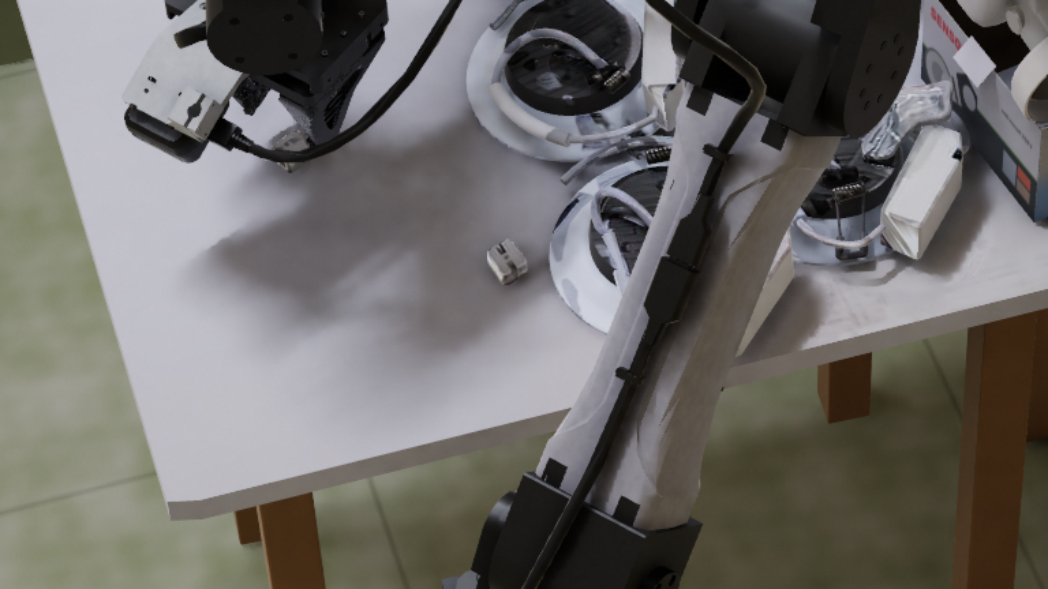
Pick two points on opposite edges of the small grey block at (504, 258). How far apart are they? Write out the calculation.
Real span ≈ 2.1 cm
Endpoints: (495, 245), (518, 278)
Span in pixels = √((518 - 495)² + (278 - 245)²) = 40 px
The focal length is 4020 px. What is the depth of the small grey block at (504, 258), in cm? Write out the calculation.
Distance = focal length · real span / span in pixels = 4020 · 2.1 / 40 = 211.1 cm
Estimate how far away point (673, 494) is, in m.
1.803
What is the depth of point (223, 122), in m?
2.048
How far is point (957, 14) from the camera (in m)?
2.164
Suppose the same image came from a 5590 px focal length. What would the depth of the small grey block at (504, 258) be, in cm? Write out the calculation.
Distance = focal length · real span / span in pixels = 5590 · 2.1 / 40 = 293.5 cm
